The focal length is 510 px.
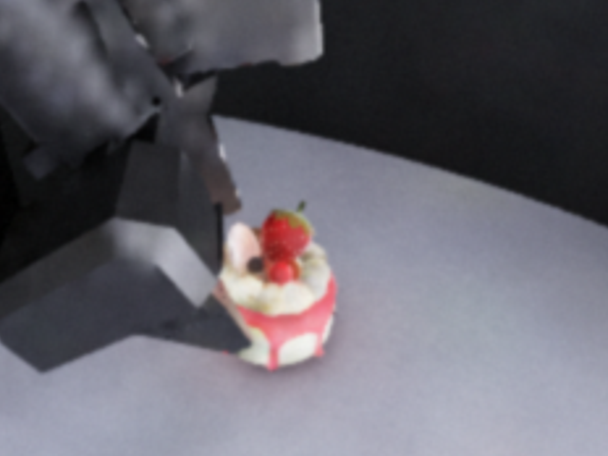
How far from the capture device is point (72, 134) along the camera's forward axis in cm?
14.6

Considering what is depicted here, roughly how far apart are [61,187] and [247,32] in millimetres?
68

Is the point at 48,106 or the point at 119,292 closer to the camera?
the point at 119,292

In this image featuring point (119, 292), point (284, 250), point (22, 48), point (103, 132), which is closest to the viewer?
point (119, 292)

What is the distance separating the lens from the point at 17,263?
0.106 meters

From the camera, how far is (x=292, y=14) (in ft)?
0.456

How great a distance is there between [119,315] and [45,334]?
0.021 m

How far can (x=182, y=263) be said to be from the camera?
10.5 cm

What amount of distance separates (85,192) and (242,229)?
0.131 meters

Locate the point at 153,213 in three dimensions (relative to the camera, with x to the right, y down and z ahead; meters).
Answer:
(-0.031, -0.003, 0.103)

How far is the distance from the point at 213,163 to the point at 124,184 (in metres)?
0.140

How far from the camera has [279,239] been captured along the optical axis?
0.233 meters

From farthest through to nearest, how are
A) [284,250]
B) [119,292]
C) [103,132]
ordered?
1. [284,250]
2. [103,132]
3. [119,292]

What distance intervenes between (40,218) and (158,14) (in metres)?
0.066

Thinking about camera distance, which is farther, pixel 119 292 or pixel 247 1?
pixel 247 1

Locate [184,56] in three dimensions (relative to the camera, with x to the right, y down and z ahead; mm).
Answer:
(-34, -52, 142)

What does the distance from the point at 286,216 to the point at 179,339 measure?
8.4 centimetres

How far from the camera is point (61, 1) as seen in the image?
0.123 m

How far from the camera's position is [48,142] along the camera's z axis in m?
0.150

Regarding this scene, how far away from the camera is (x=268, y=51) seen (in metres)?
0.145

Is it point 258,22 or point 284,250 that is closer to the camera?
point 258,22

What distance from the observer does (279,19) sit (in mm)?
139

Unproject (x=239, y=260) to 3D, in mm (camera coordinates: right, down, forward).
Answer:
(-30, 15, 234)
